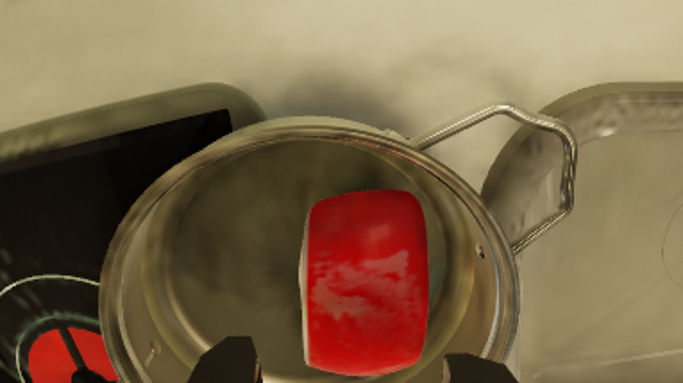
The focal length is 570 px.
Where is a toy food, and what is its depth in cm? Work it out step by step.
Location: (345, 240)
Edge pixels: (300, 282), (428, 282)
Size in pixels = 428 - 300 = 128 px
True size ≈ 2.8 cm
Depth = focal length × true size / size in pixels = 570 × 2.8 / 128 = 12.5 cm
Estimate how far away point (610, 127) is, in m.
0.133
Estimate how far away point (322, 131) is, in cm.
10.5
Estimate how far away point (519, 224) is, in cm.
14.8
